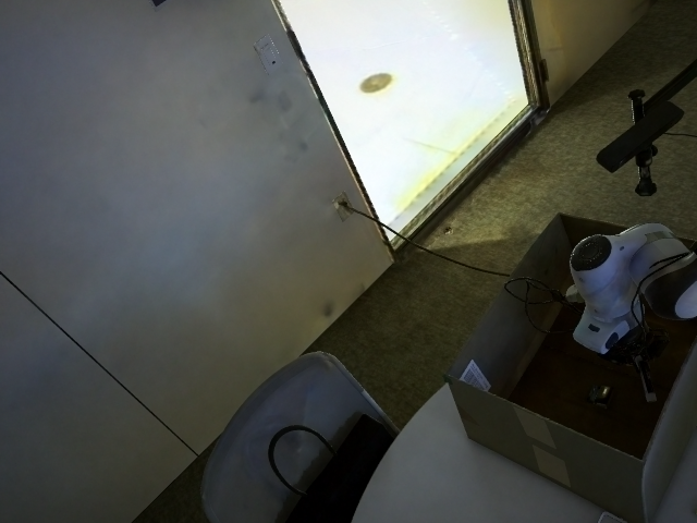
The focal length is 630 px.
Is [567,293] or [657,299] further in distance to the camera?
[567,293]

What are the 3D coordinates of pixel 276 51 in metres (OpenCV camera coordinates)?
(-0.245, -0.710, 2.128)

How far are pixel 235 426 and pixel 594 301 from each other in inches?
29.63

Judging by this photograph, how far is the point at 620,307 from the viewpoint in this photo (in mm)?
1064

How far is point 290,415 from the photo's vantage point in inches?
55.14

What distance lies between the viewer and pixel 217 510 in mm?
1275

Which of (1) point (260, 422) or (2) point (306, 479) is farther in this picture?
(2) point (306, 479)

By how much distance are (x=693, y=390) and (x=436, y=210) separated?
6.119 ft

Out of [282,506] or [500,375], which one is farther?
[282,506]

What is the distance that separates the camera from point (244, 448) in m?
1.335

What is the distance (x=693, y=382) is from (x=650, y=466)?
0.676ft

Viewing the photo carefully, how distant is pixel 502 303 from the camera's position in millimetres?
1267

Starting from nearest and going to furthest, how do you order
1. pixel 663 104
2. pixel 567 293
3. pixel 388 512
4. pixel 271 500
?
pixel 663 104 → pixel 567 293 → pixel 388 512 → pixel 271 500

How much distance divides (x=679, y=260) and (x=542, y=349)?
0.515 m

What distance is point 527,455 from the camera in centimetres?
121.2

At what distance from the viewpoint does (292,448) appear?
142.1 centimetres

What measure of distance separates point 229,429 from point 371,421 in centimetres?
32.6

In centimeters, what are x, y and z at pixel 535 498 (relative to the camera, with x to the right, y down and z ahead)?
(36.2, 45.9, 121.8)

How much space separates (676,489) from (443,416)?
475 mm

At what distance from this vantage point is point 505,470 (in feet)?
4.193

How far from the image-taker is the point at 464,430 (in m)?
1.372

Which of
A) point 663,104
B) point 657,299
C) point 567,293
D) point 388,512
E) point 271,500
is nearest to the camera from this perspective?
point 657,299

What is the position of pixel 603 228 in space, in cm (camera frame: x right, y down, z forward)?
(52.8, -6.9, 130.0)
